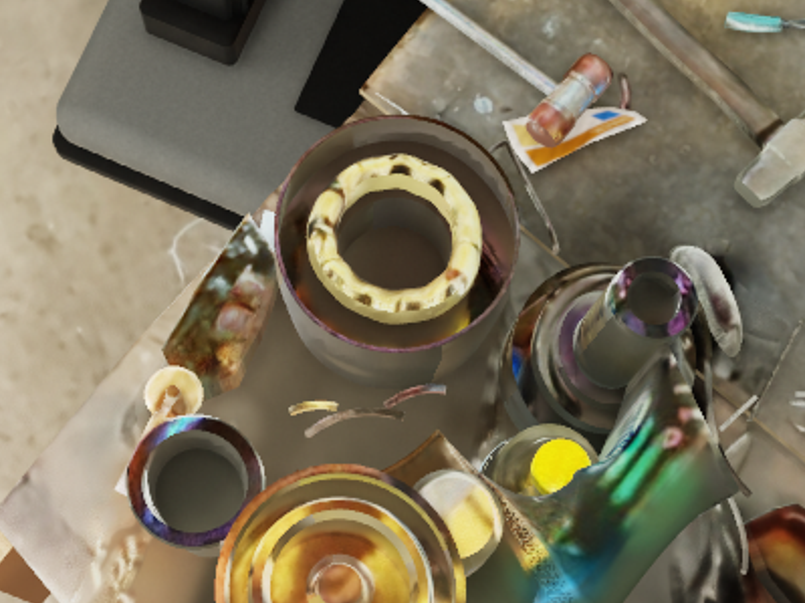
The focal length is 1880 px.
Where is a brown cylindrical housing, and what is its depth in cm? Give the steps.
Position in the image: (386, 283)
Edges: (278, 198), (458, 366)
Size in pixels = sqrt((458 - 278)**2 + (366 - 198)**2) = 246 px
Physical size ~ 19.9 cm
Depth = focal length * physical size / size in pixels = 1880 * 19.9 / 246 = 152.1 cm
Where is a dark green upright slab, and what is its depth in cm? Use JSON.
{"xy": [596, 555], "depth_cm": 119.9}
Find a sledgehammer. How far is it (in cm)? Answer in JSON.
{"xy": [777, 138], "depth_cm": 152.7}
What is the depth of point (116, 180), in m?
2.479
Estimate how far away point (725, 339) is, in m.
1.511
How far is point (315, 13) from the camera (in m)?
2.389
